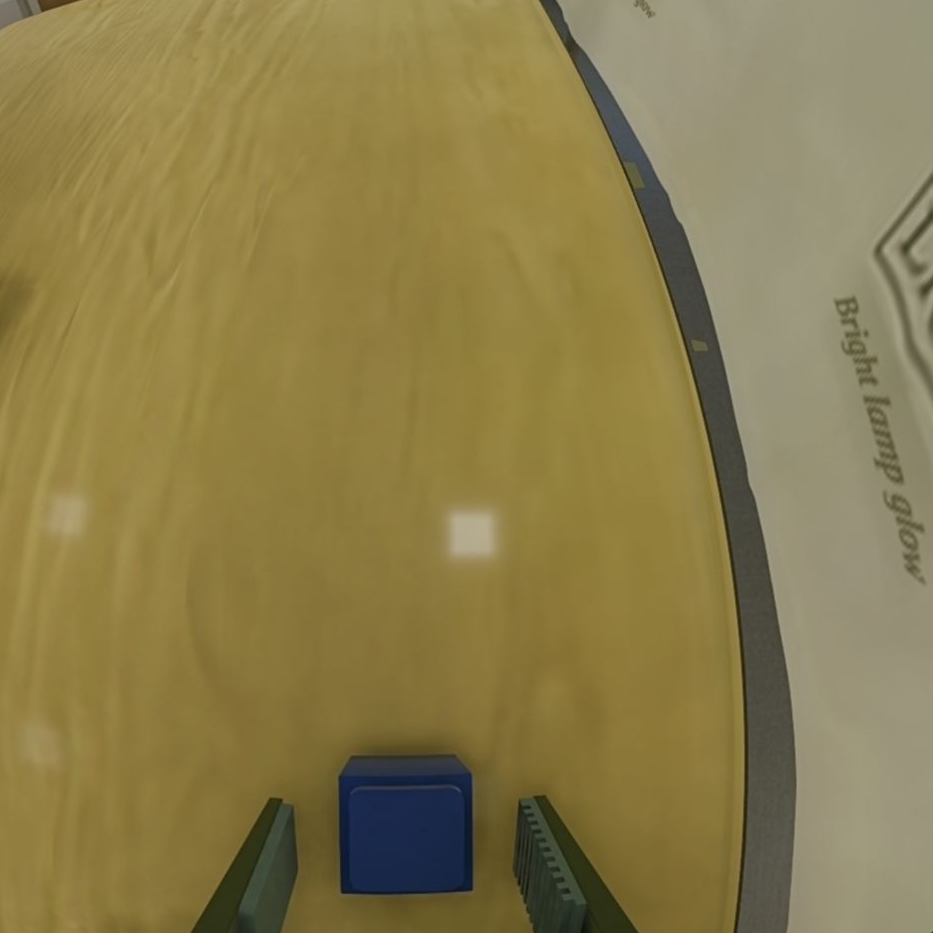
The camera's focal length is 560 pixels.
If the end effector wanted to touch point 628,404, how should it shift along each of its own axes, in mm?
86 right; 126 up; 69 forward
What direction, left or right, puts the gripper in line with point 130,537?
left
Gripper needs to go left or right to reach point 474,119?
right
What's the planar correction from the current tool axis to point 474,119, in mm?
41 right; 303 up
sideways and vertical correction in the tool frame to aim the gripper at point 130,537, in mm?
96 left; 76 up
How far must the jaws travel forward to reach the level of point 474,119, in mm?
124
